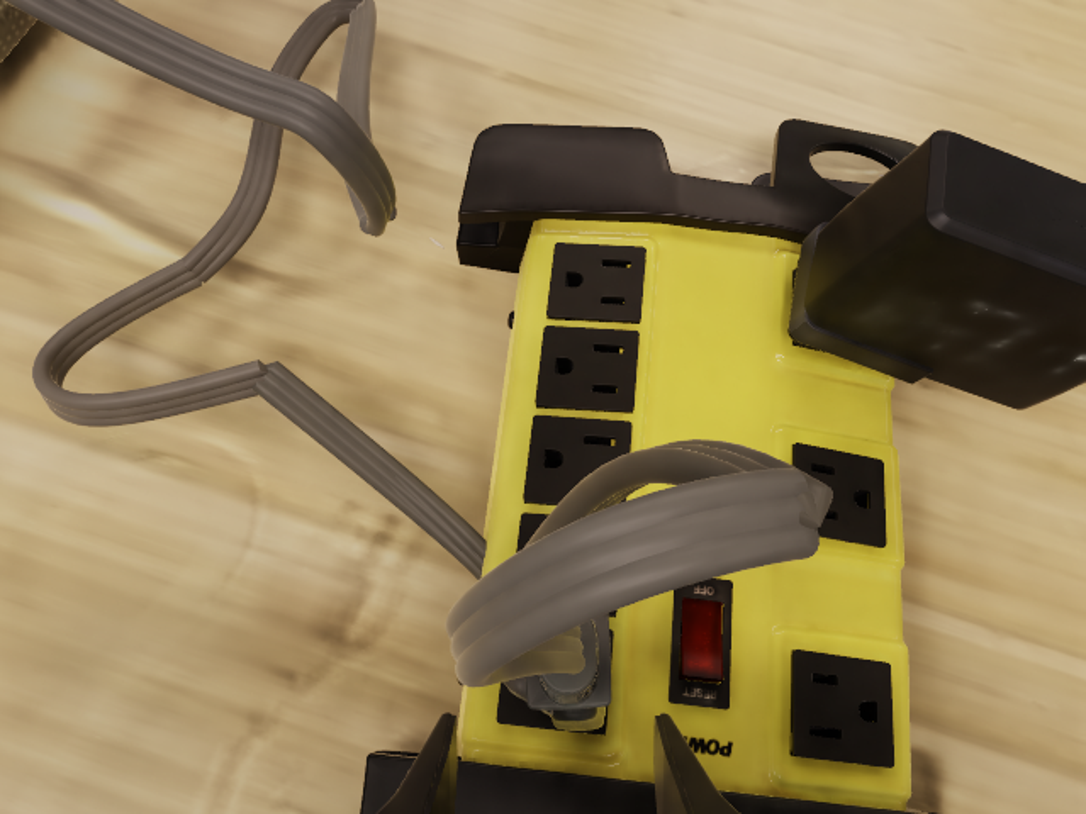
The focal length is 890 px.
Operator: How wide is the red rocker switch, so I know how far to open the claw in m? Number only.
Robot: 0.011
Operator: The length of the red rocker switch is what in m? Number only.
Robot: 0.021
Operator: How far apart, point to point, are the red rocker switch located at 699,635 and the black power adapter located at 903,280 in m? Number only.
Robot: 0.102
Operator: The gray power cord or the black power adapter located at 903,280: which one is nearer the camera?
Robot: gray power cord
